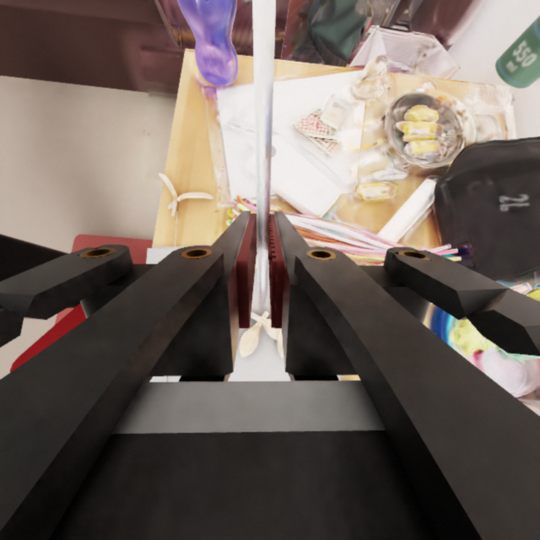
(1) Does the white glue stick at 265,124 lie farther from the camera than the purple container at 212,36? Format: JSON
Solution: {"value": false}
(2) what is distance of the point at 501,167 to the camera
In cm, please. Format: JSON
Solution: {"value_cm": 31.1}
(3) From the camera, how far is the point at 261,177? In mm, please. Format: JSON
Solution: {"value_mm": 100}
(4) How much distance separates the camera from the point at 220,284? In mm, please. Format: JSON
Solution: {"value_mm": 44}
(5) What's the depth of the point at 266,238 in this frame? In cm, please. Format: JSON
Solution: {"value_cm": 12.4}
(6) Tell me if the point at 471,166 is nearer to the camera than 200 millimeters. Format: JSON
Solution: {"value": false}
